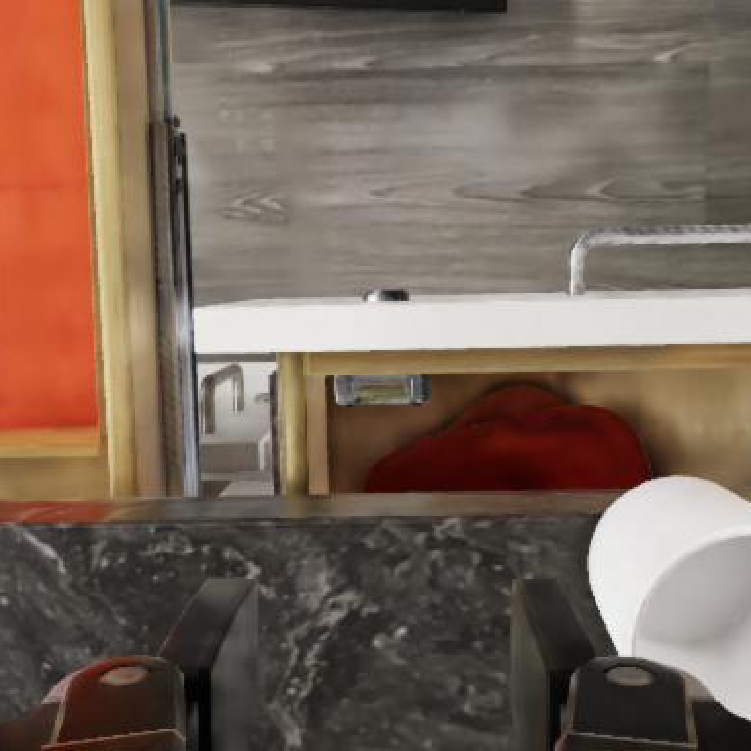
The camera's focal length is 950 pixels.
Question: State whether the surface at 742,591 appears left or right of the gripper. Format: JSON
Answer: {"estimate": "right"}

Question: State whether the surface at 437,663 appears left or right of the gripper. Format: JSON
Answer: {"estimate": "right"}

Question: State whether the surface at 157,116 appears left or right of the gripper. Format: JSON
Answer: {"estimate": "left"}

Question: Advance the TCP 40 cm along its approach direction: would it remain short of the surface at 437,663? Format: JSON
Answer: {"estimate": false}

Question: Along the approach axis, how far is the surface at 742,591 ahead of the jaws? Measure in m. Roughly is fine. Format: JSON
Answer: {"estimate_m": 0.19}

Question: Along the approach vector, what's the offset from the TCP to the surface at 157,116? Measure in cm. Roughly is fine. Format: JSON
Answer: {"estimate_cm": 32}

